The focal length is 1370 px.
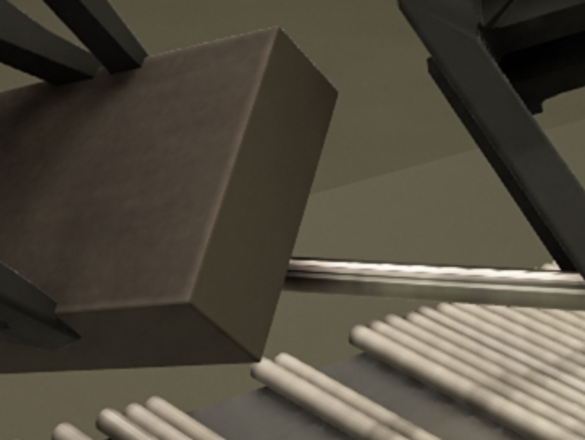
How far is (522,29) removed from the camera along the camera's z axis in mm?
288

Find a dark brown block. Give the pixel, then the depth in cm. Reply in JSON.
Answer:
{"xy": [183, 167], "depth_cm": 28.7}

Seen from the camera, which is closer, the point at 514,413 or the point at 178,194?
the point at 178,194

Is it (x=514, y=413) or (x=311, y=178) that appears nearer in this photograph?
(x=311, y=178)

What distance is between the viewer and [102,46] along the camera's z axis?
1.030 ft

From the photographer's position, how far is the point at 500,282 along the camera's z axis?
0.281 m

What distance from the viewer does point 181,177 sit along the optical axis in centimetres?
28.5

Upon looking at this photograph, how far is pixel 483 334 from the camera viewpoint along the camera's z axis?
1.609 feet

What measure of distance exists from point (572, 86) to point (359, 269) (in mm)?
66

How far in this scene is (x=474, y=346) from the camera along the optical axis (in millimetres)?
481

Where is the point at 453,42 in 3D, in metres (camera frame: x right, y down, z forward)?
(0.033, -0.037, 0.284)

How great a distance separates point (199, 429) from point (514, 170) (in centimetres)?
16.9

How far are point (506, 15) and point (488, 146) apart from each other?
31 millimetres

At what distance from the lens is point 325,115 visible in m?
0.306

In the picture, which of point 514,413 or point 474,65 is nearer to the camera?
point 474,65

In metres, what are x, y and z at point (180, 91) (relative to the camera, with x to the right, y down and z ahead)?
(-0.025, -0.028, 0.303)

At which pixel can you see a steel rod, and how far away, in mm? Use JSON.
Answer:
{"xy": [574, 287], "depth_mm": 274}

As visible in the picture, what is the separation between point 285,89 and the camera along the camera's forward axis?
11.60 inches

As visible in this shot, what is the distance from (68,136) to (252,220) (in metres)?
0.061
